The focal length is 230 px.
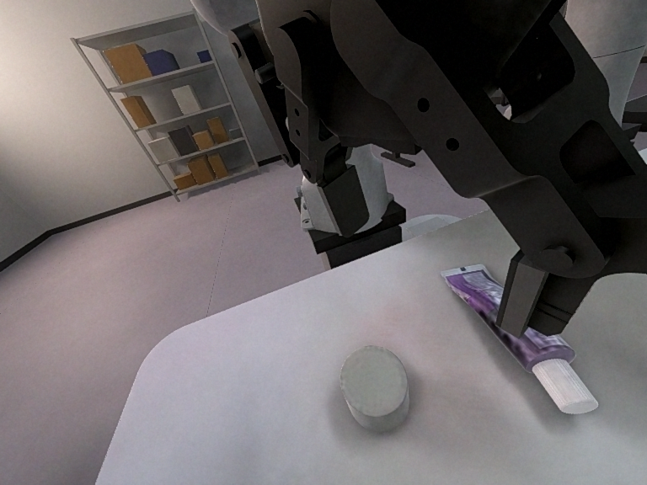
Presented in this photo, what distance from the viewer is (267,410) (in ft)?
0.73

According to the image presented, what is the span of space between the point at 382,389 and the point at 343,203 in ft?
0.49

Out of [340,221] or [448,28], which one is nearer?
[448,28]

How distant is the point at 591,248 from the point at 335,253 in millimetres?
359

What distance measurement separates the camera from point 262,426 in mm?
212

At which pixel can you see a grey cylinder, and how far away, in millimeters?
(385, 399), 174 millimeters

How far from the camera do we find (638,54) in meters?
0.37

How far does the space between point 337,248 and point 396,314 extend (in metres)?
0.16

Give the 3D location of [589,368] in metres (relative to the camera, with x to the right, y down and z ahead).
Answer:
(0.217, 0.103, 0.190)

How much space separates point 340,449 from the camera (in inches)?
7.32

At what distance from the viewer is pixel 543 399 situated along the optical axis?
0.18 m

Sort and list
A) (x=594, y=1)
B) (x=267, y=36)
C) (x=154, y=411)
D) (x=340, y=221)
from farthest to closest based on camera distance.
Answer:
(x=594, y=1)
(x=154, y=411)
(x=340, y=221)
(x=267, y=36)

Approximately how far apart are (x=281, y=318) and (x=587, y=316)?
0.32 metres

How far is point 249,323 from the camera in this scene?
1.020 ft

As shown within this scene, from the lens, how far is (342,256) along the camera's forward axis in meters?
0.41

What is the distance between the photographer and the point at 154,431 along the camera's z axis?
0.23 metres

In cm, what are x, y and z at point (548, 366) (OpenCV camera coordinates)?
(16.8, 9.3, 17.4)

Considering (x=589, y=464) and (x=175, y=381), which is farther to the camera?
(x=175, y=381)
